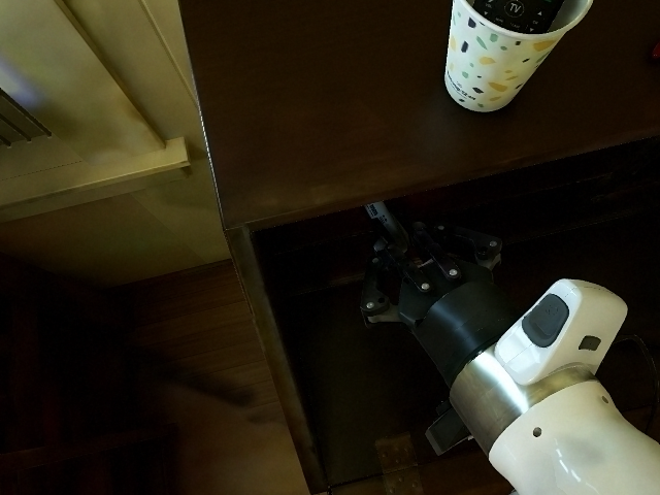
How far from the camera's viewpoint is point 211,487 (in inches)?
53.37

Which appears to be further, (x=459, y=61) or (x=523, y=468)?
(x=459, y=61)

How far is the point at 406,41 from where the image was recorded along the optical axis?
1.470 ft

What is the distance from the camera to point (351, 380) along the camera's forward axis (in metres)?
0.621

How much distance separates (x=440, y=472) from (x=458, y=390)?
289mm

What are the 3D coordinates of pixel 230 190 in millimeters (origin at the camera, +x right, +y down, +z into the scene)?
(-78, -45, 417)

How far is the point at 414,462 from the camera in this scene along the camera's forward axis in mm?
595

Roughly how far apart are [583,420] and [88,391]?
3.794ft

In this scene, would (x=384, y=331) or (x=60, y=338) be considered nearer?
(x=384, y=331)

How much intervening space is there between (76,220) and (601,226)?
89.8 centimetres

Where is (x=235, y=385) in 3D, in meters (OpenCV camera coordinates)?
(-0.253, 0.369, 1.420)

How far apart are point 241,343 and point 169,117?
0.821m

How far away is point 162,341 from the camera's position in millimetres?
1458

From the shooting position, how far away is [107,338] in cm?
136.1

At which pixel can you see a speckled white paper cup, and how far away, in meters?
(483, 58), 0.356 meters

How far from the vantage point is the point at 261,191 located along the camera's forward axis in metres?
0.416

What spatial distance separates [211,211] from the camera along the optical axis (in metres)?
1.139

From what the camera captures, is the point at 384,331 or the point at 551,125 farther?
the point at 384,331
